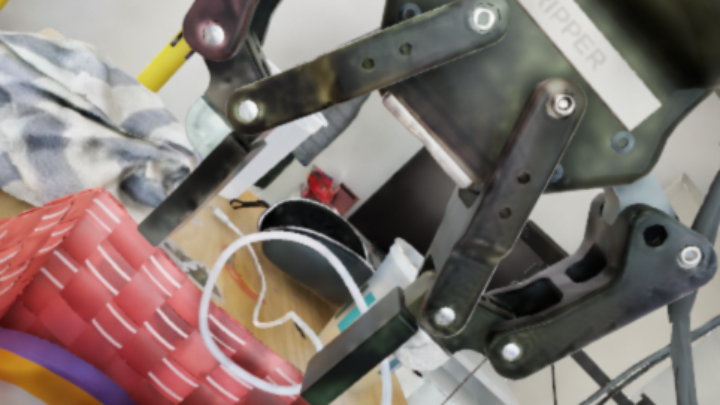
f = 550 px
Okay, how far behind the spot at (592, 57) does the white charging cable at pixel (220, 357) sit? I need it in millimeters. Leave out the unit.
94
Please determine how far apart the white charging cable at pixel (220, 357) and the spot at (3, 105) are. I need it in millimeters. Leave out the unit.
219
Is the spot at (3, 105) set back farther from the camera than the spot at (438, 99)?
Yep
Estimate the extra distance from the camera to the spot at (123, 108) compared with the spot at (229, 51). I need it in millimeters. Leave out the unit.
280
